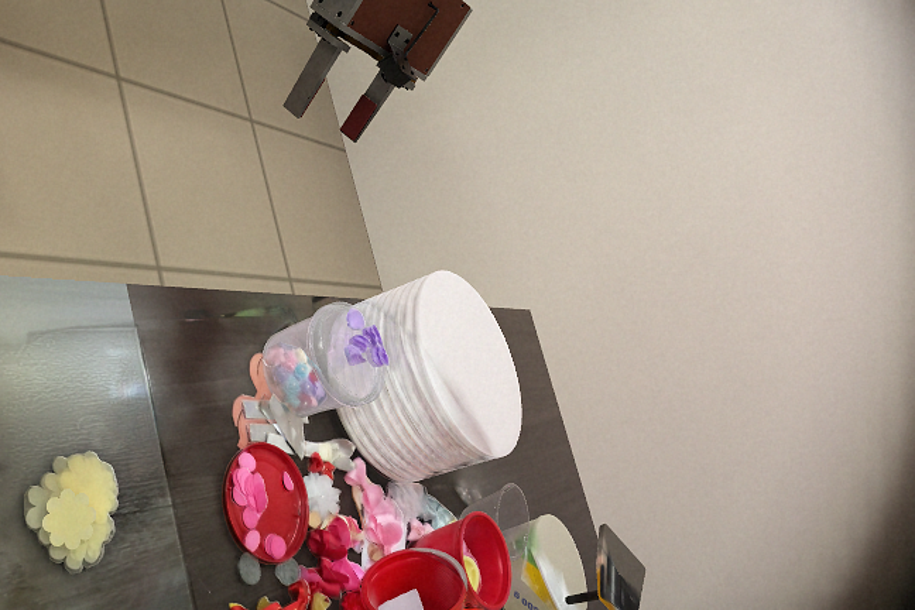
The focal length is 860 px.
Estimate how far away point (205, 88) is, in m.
2.169
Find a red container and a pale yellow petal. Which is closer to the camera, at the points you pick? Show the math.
Red container: at (421, 590), depth: about 86.5 cm
Pale yellow petal: at (69, 513), depth: about 57.5 cm
Depths: 57.5 < 86.5
Answer: pale yellow petal
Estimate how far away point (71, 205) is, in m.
1.681
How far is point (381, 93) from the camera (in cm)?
85.2
